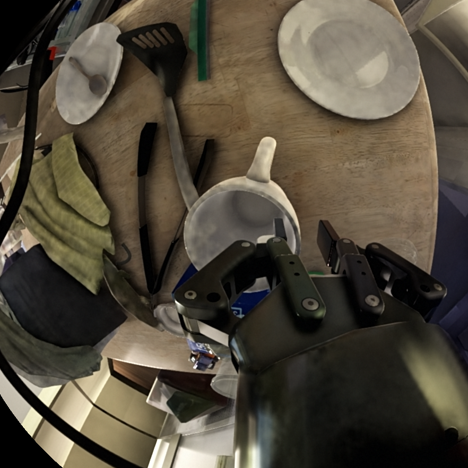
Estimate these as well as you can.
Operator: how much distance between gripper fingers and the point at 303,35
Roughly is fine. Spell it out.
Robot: Twenty-two centimetres
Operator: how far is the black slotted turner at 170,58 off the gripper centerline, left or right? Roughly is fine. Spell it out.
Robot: Left by fourteen centimetres
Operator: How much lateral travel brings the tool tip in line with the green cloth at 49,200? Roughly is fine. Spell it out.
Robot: Left by thirty-seven centimetres
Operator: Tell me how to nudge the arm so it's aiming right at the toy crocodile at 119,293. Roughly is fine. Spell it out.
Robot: Left by twenty-nine centimetres; down by sixteen centimetres
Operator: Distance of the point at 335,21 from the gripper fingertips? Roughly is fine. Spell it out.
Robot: Twenty-five centimetres
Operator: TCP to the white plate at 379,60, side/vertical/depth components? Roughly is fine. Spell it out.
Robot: Right by eleven centimetres; up by eighteen centimetres; forward by eight centimetres
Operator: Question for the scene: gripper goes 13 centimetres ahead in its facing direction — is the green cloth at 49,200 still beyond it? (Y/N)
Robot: N
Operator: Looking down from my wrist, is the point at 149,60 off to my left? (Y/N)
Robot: Y
